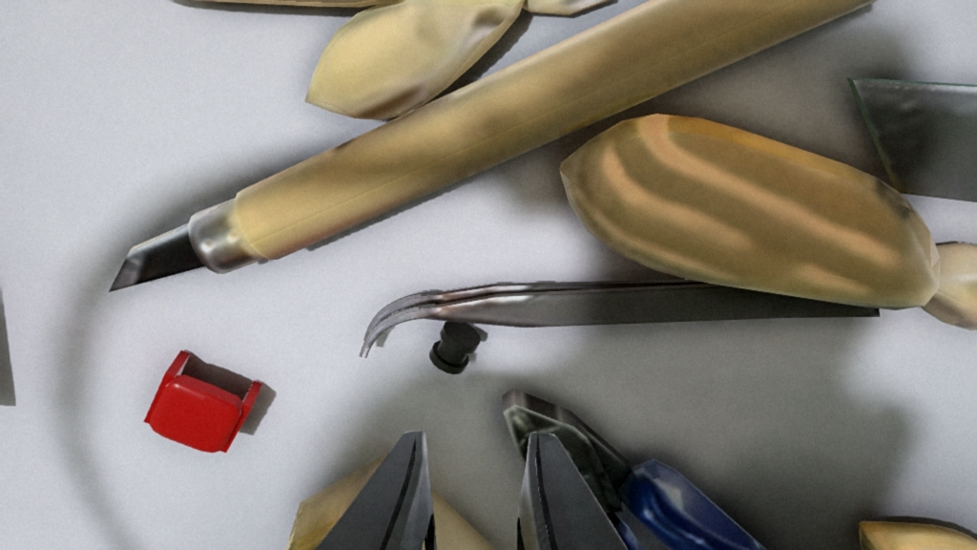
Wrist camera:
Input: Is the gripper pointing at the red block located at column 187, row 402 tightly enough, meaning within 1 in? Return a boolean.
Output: False
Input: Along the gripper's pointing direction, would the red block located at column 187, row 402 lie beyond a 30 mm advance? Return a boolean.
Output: False
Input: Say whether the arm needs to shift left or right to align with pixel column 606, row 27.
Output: From what I can see, right.
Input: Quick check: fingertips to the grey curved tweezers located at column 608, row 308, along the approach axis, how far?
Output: 0.025 m from the fingertips.
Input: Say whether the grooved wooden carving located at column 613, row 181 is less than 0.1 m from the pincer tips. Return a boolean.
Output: True
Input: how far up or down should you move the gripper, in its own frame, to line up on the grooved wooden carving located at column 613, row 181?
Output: The gripper's vertical error to the grooved wooden carving located at column 613, row 181, expressed in its own frame, is 0.041 m up.
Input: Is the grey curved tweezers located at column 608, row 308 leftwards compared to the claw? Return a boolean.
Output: False
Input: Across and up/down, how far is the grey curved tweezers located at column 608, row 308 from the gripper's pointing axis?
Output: It's 0.024 m right and 0.013 m up in the gripper's frame.
